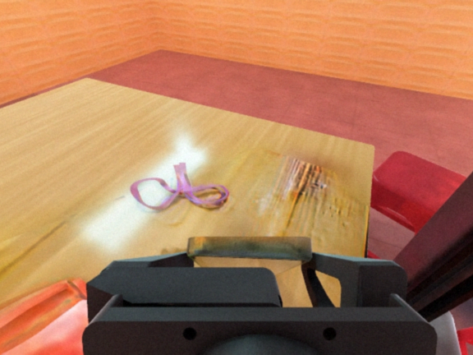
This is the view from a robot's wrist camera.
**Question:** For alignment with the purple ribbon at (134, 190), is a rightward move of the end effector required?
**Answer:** nope

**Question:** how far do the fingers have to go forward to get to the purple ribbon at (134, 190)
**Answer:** 20.9 cm

